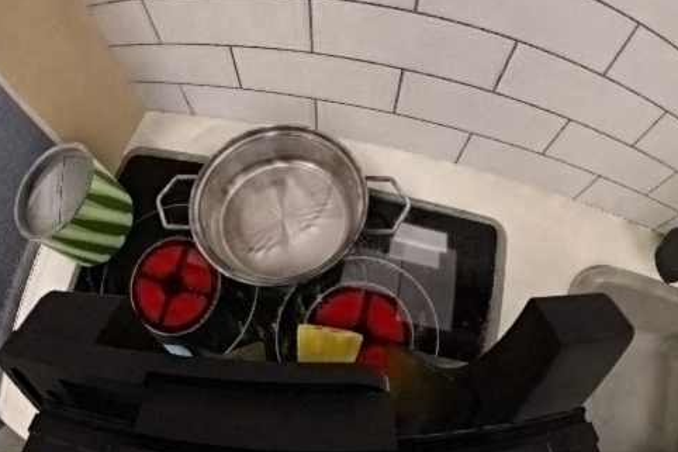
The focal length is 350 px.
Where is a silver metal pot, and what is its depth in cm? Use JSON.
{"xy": [294, 172], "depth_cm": 22.4}
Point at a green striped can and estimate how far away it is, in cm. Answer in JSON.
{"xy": [59, 216], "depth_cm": 16.7}
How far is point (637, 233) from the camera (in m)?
0.210
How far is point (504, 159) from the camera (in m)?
0.210
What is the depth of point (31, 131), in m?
0.298
